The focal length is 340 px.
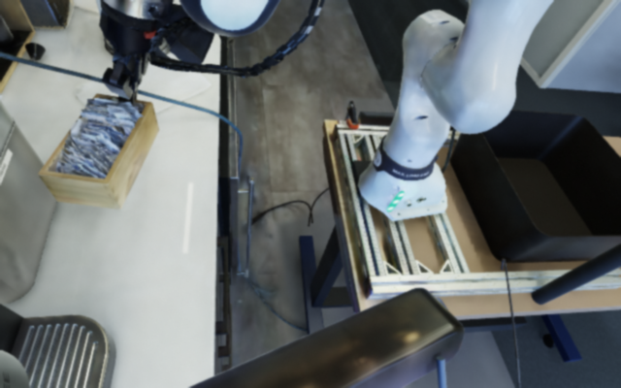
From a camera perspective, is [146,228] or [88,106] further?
[146,228]

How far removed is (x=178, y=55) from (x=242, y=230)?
4.153 ft

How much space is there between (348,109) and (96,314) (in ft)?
2.411

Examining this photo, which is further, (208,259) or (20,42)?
(20,42)

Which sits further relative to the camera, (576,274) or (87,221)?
(576,274)

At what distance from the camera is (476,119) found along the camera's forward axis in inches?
19.62

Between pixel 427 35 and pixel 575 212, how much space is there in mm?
764

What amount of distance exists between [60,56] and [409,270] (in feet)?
3.285

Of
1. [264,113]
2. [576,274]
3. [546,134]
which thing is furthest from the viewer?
[264,113]

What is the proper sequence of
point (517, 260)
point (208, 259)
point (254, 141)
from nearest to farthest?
point (208, 259)
point (517, 260)
point (254, 141)

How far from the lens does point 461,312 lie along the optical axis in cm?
73.0

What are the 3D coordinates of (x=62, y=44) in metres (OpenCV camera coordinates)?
(-0.650, -0.393, 0.889)

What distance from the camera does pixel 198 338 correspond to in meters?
0.531

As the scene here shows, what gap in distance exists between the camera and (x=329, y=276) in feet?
3.703

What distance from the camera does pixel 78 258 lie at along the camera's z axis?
57.1 cm

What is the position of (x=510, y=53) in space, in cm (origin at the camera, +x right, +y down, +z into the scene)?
(28.0, -19.6, 47.4)

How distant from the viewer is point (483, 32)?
0.467 metres

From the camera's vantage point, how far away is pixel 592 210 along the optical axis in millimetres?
933

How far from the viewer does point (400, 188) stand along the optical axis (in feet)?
2.388

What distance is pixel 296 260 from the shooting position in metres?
1.588

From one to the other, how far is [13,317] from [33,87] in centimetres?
57.9

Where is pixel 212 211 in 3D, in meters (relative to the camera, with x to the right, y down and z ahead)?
(-0.193, 0.035, 0.669)

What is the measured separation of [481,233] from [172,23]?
82.2 cm
